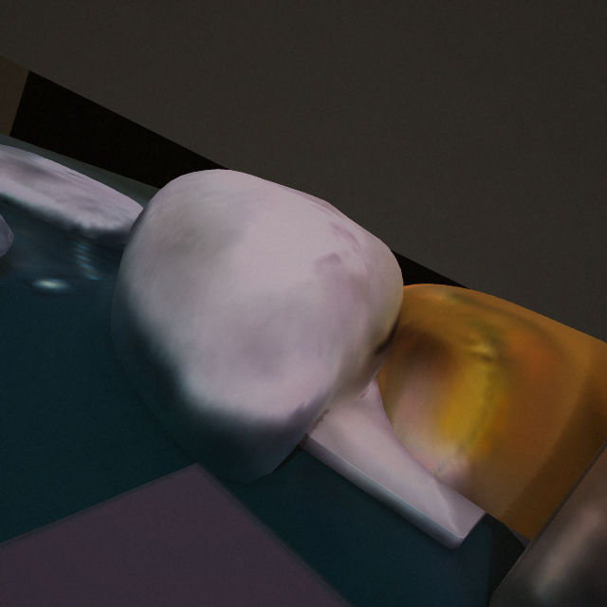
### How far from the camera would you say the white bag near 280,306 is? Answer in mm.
roughly 173 mm

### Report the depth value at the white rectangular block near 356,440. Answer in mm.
roughly 256 mm

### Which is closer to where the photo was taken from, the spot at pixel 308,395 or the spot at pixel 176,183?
the spot at pixel 308,395

